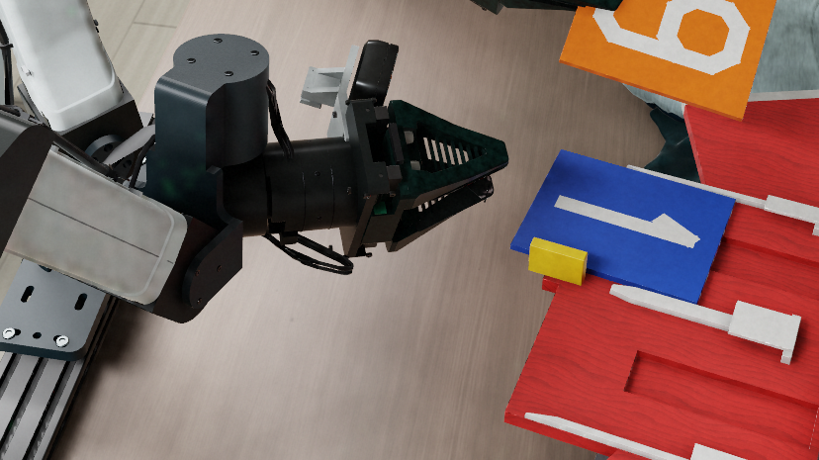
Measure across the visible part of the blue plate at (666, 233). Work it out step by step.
Real span ≈ 12.4 cm
Edge pixels: (534, 200), (716, 252)
Span in pixels = sqrt((716 - 534)^2 + (252 - 200)^2) = 189 px
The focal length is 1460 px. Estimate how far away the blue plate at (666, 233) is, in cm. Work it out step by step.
Distance = focal length * real span / span in pixels = 1460 * 12.4 / 189 = 95.8 cm
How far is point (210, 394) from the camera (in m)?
1.02
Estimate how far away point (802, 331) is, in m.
0.91
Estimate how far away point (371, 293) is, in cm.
109.6
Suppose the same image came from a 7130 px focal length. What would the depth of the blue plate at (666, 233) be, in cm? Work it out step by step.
Distance = focal length * real span / span in pixels = 7130 * 12.4 / 189 = 467.8 cm
